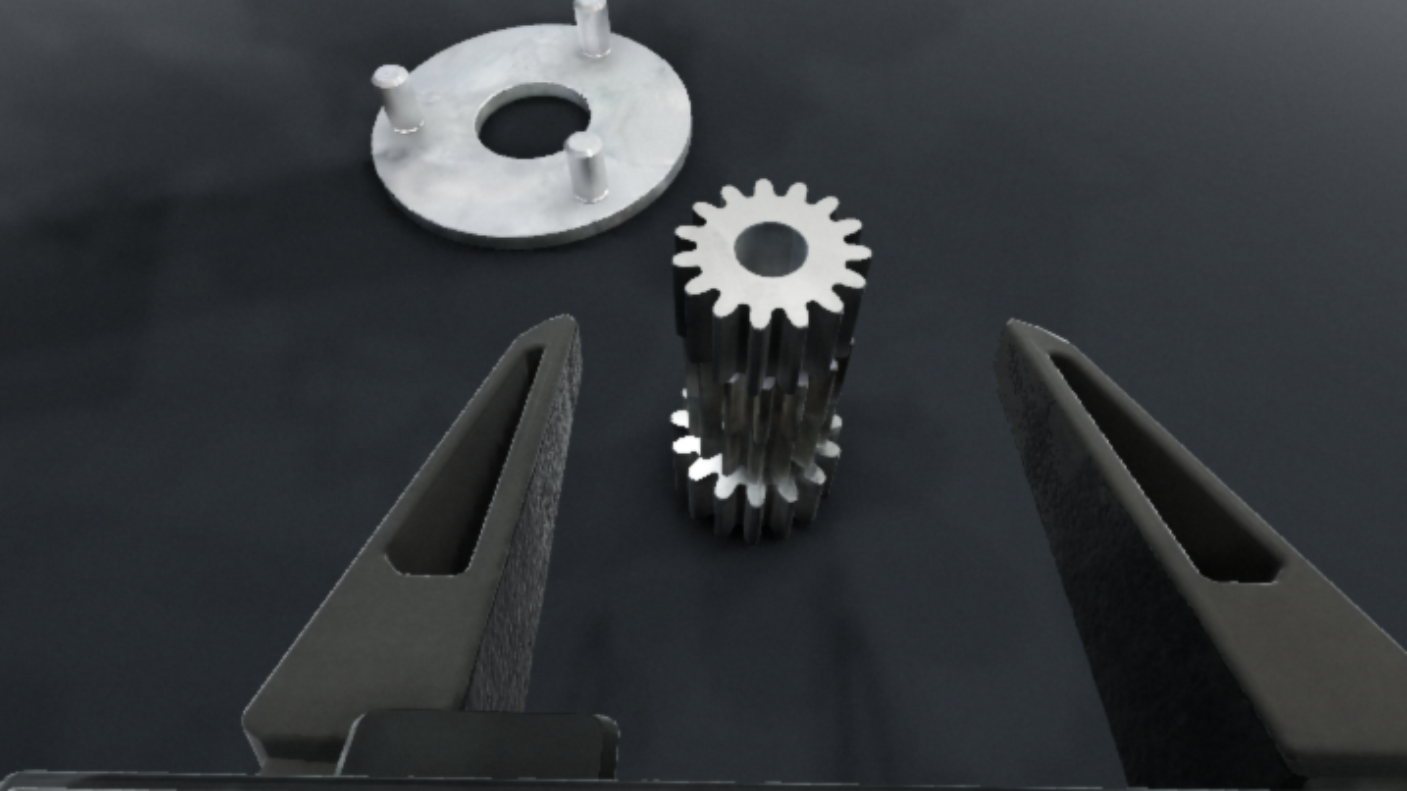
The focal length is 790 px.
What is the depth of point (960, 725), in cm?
21.4
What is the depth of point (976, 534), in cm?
24.4
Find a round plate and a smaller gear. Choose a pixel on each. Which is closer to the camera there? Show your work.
Round plate: at (479, 203), depth: about 31.4 cm
Smaller gear: at (734, 265), depth: about 16.3 cm
Compare the depths: 16.3 < 31.4
Closer to the camera: smaller gear
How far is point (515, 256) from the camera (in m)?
0.309
